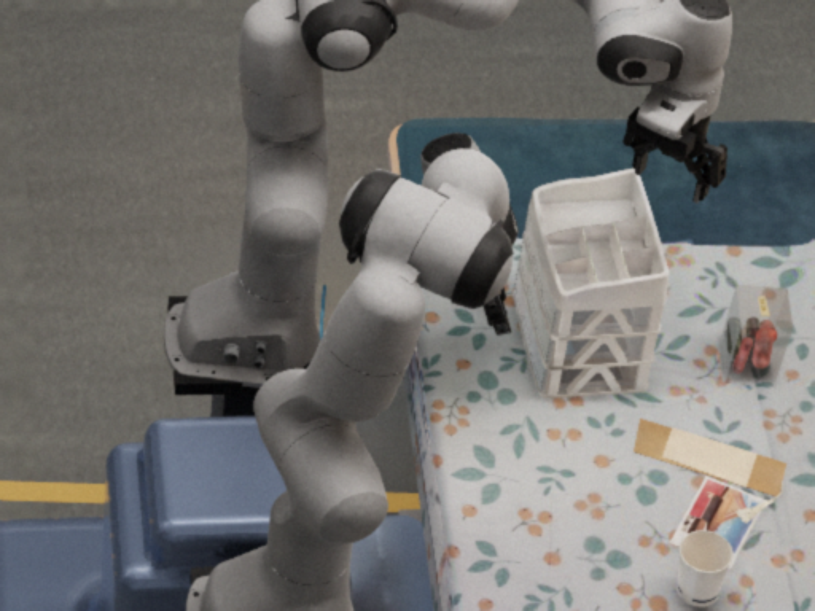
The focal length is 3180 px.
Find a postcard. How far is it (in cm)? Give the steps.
Position in the image: (712, 509)
Edge pixels: (689, 506), (748, 536)
Span in pixels = sqrt((748 - 689)^2 + (536 - 506)^2) = 66 px
True span ≈ 9.2 cm
Distance = focal length * true span / span in pixels = 3180 * 9.2 / 66 = 443.3 cm
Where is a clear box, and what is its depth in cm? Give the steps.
Position in the image: (768, 309)
Edge pixels: (754, 381), (759, 286)
Span in pixels = sqrt((759 - 754)^2 + (381 - 286)^2) = 95 px
True span ≈ 14.0 cm
Distance = focal length * true span / span in pixels = 3180 * 14.0 / 95 = 468.6 cm
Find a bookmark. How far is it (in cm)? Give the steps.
Position in the image: (705, 457)
Edge pixels: (633, 450), (778, 496)
Span in pixels = sqrt((778 - 633)^2 + (496 - 450)^2) = 152 px
True span ≈ 21.3 cm
Distance = focal length * true span / span in pixels = 3180 * 21.3 / 152 = 445.6 cm
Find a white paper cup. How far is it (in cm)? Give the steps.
Position in the image: (694, 587)
Edge pixels: (702, 606), (708, 531)
Span in pixels = sqrt((708 - 702)^2 + (606 - 531)^2) = 75 px
True span ≈ 10.2 cm
Distance = focal length * true span / span in pixels = 3180 * 10.2 / 75 = 432.5 cm
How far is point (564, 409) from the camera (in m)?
4.550
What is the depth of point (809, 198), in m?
4.902
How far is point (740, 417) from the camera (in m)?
4.571
